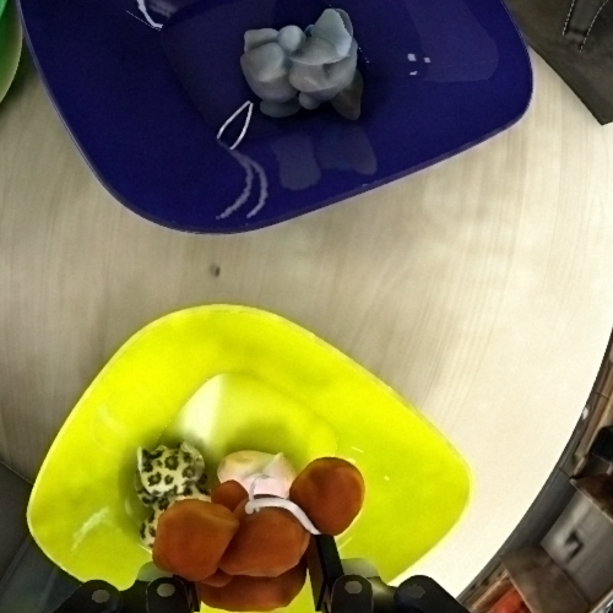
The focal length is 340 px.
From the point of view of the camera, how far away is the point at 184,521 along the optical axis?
6.8cm

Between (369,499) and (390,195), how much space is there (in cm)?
18.7

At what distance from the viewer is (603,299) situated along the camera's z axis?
25.3cm

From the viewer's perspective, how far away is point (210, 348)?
16.3 cm

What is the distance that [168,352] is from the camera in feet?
0.460

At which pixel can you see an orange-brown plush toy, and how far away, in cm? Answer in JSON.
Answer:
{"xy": [222, 543], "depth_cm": 7.5}

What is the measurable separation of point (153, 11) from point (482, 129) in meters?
0.181

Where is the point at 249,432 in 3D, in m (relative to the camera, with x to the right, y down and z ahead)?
(-0.034, 0.078, 0.199)

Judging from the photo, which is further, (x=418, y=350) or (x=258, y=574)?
(x=418, y=350)

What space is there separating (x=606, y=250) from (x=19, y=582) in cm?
52.4

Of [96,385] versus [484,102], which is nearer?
[96,385]

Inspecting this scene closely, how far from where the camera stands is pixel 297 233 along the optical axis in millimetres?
185

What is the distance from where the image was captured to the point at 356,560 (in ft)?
0.301

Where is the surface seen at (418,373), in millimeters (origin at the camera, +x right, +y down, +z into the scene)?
(76, 43, 220)

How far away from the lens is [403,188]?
19.2cm

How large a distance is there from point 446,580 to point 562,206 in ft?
1.376

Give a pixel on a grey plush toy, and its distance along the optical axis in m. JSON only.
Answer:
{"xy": [326, 70], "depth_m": 0.124}

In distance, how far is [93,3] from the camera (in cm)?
10.1

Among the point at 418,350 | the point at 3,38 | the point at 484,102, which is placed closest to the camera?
the point at 3,38
